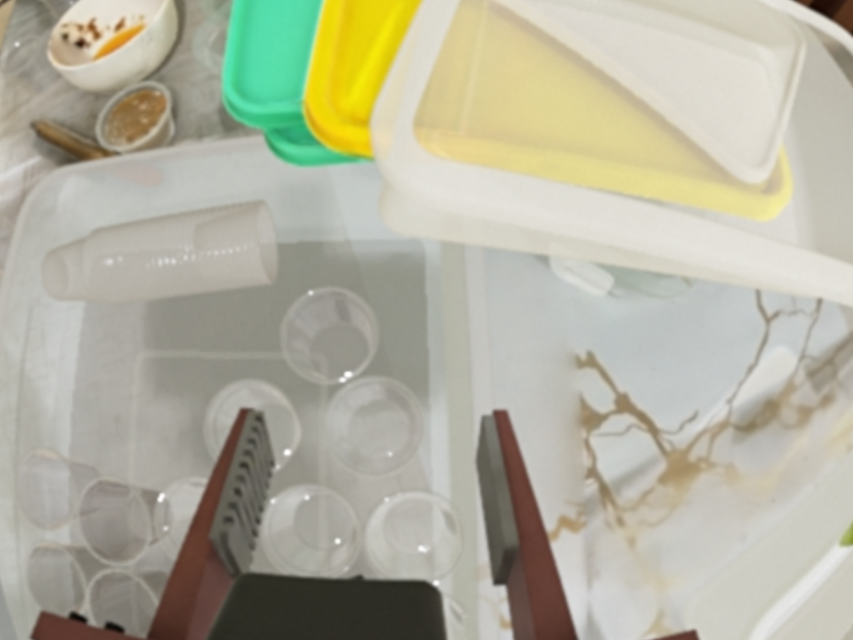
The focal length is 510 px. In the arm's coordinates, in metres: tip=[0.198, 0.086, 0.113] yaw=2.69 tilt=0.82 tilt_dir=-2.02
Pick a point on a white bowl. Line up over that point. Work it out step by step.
White bowl: pixel (109, 28)
Going straight down, the gripper lands at: (387, 444)
Offset right in the image ≈ -0.232 m
Offset up in the image ≈ 0.309 m
Image right, in the arm's axes = (cos(yaw), sin(yaw)) = (cos(2.69), sin(2.69)) = (-0.900, 0.436)
Image up, in the arm's axes = (-sin(yaw), cos(yaw)) = (-0.436, -0.900)
Move = offset right × image right + offset up × image up = -0.232 × (-0.900, 0.436) + 0.309 × (-0.436, -0.900) = (0.074, -0.379) m
Goal = tip + move = (0.198, 0.086) + (0.074, -0.379) = (0.272, -0.293) m
Length of the move = √(0.074² + (-0.379)²) = 0.386 m
Already lined up (within 0.02 m)? 0.386 ≥ 0.02, so no
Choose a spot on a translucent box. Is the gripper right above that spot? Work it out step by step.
Translucent box: pixel (783, 129)
Going straight down, the gripper lands at: (387, 444)
Offset right in the image ≈ 0.185 m
Offset up in the image ≈ 0.123 m
Image right, in the arm's axes = (cos(yaw), sin(yaw)) = (cos(2.69), sin(2.69)) = (-0.900, 0.436)
Image up, in the arm's axes = (-sin(yaw), cos(yaw)) = (-0.436, -0.900)
Move = offset right × image right + offset up × image up = 0.185 × (-0.900, 0.436) + 0.123 × (-0.436, -0.900) = (-0.220, -0.030) m
Goal = tip + move = (0.198, 0.086) + (-0.220, -0.030) = (-0.022, 0.056) m
Length of the move = √((-0.220)² + (-0.030)²) = 0.222 m
Lined up (within 0.02 m)? 0.222 ≥ 0.02, so no
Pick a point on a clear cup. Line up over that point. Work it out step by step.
Clear cup: pixel (46, 492)
Going straight down, the gripper lands at: (387, 444)
Offset right in the image ≈ -0.191 m
Offset up in the image ≈ -0.041 m
Image right, in the arm's axes = (cos(yaw), sin(yaw)) = (cos(2.69), sin(2.69)) = (-0.900, 0.436)
Image up, in the arm's axes = (-sin(yaw), cos(yaw)) = (-0.436, -0.900)
Move = offset right × image right + offset up × image up = -0.191 × (-0.900, 0.436) + (-0.041) × (-0.436, -0.900) = (0.190, -0.046) m
Goal = tip + move = (0.198, 0.086) + (0.190, -0.046) = (0.388, 0.040) m
Length of the move = √(0.190² + (-0.046)²) = 0.195 m
Already lined up (within 0.02 m)? 0.195 ≥ 0.02, so no
